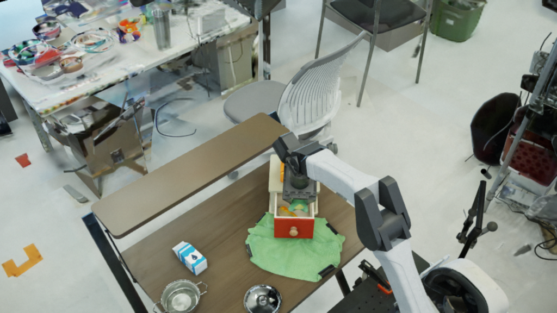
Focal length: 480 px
Taking depth into account, what's the distance between the green cloth at (322, 250) and the silver lid at (268, 303)? Answer in m. A rough figure will do.

0.2 m.

How far off is the silver pot at (178, 292) from the side chair at (394, 14)?
A: 4.6 m B: 2.2 m

B

how far away is the silver pot at (178, 292) from the camera in this shot
A: 1.3 m B: 0.4 m C: 0.7 m

A

Please tell me whether the silver lid at (268, 303) or the side chair at (394, 14) is farther from the camera.
A: the silver lid B: the side chair

B

What's the distance from my viewpoint to the spot at pixel (478, 212)?
A: 1.2 m B: 0.7 m

A

Say the depth of the green cloth at (322, 250).
A: 1.0 m B: 1.4 m

B

camera to the spot at pixel (82, 208) distance pls
A: 10.4 m B: 2.4 m C: 5.0 m

B

